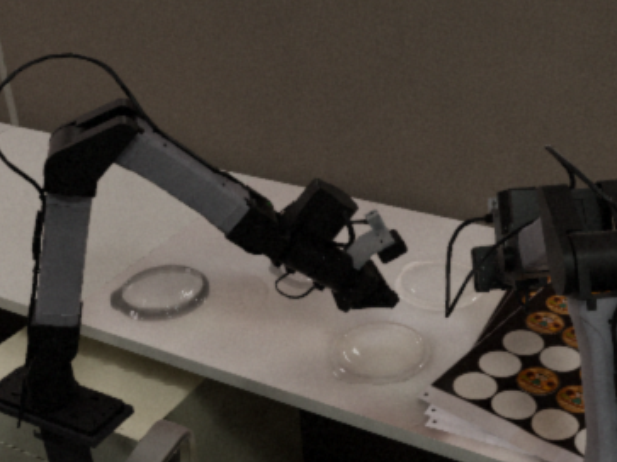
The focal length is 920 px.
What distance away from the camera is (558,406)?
50.15 inches

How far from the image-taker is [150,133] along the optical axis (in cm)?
116.8

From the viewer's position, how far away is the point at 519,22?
1519mm

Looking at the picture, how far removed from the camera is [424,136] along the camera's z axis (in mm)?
1723

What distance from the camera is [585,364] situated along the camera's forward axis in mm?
928

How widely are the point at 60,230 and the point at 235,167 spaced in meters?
0.837

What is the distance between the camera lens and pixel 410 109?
1711 mm

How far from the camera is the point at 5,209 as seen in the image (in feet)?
6.350

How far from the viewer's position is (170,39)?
1.942 metres

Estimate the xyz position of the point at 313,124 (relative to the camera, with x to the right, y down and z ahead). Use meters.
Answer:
(0.011, -0.213, 1.847)

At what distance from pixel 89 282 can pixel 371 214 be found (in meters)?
0.599

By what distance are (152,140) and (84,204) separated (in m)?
0.119

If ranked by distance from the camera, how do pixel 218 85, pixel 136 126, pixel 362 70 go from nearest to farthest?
pixel 136 126
pixel 362 70
pixel 218 85

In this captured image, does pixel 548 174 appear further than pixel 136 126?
Yes

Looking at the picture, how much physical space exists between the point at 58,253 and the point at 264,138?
0.782 m

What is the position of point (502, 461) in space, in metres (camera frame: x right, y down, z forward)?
(0.254, 0.302, 1.202)

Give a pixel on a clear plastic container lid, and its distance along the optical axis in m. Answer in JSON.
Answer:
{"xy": [369, 340], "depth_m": 1.436}
